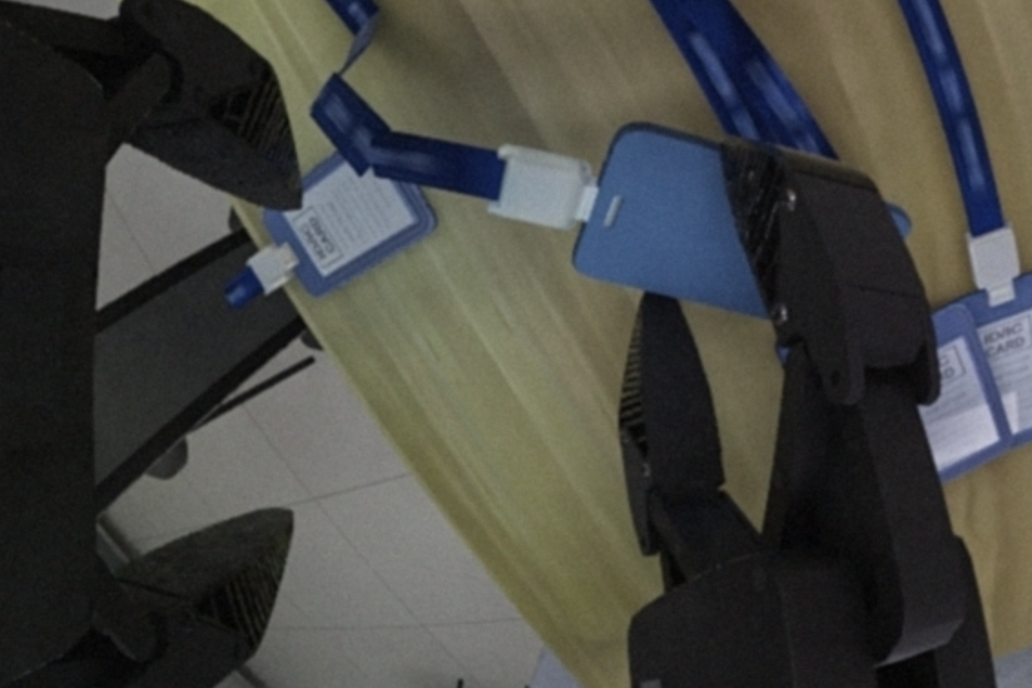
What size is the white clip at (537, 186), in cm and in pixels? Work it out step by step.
Physical span ≈ 3.0 cm
Edges: (503, 179), (594, 199)
Apparent span = √((594 - 503)² + (199 - 179)²) = 93 px
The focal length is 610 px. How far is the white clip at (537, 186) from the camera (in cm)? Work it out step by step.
Distance from the camera = focal length · physical span / apparent span = 610 · 3.0 / 93 = 19.7 cm
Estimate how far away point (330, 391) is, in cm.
148.0
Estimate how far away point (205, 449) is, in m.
1.818
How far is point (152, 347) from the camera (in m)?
0.498
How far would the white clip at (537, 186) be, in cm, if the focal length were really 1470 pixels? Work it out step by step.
Distance from the camera = focal length · physical span / apparent span = 1470 · 3.0 / 93 = 47.4 cm
